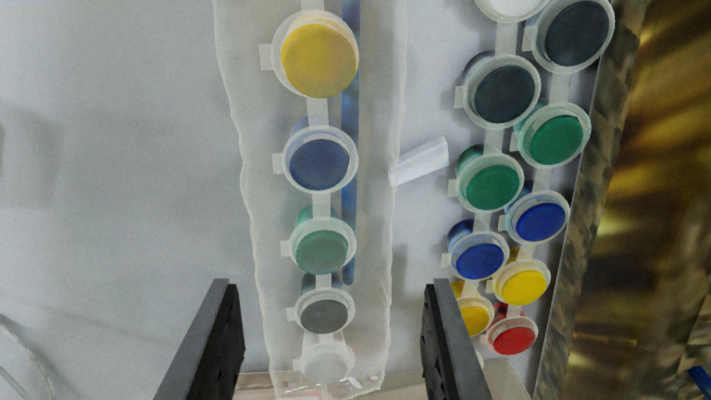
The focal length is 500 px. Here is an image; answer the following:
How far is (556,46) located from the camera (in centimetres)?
12.1

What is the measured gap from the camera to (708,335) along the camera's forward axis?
0.139 meters

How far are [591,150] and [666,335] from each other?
2.18 inches

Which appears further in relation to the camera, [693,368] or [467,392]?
[693,368]

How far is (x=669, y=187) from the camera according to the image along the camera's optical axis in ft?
0.381

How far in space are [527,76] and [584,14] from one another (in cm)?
1.8

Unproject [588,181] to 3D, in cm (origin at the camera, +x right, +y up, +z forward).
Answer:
(7.2, 0.6, 15.3)

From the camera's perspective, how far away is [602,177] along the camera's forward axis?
14.5cm

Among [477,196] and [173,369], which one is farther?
[477,196]

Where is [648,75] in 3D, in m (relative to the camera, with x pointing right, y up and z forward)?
(0.070, 0.030, 0.118)

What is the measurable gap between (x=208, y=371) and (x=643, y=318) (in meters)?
0.114

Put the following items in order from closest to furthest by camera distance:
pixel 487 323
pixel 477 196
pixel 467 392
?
pixel 467 392 → pixel 477 196 → pixel 487 323

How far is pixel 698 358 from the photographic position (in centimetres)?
14.5

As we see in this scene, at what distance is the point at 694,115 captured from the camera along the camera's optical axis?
0.105 metres

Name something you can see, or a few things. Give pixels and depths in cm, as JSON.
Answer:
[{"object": "small white block", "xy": [438, 147], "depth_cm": 14.5}, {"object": "paint pot strip", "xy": [286, 78], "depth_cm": 11.0}]

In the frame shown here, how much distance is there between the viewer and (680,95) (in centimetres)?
10.8

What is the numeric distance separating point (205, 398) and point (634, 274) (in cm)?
11.4

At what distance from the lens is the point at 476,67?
0.129 m
